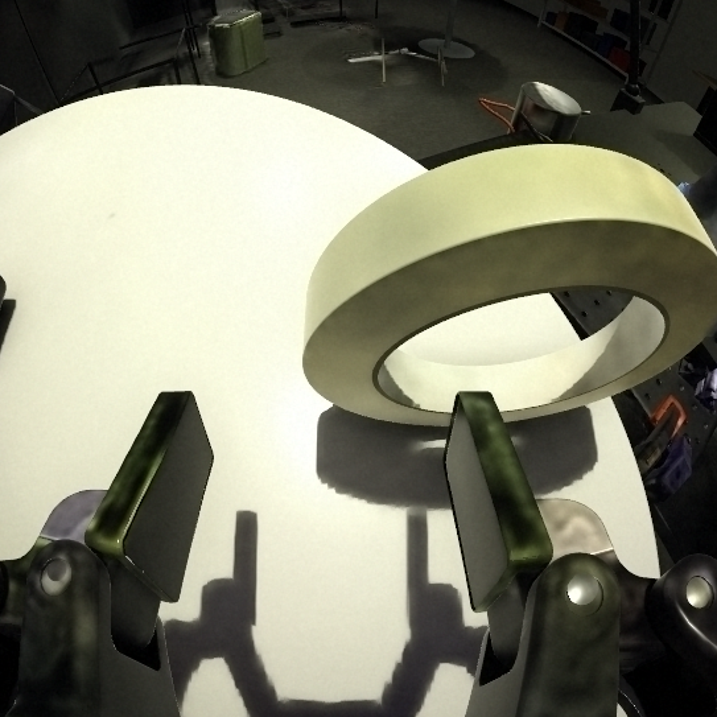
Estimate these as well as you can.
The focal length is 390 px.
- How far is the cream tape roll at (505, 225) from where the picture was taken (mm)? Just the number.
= 47
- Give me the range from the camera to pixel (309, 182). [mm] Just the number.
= 199
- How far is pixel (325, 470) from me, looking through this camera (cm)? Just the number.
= 13.7
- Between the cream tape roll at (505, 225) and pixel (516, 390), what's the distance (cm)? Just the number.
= 9.5
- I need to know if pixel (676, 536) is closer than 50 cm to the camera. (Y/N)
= Y.
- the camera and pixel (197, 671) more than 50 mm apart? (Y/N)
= Y.
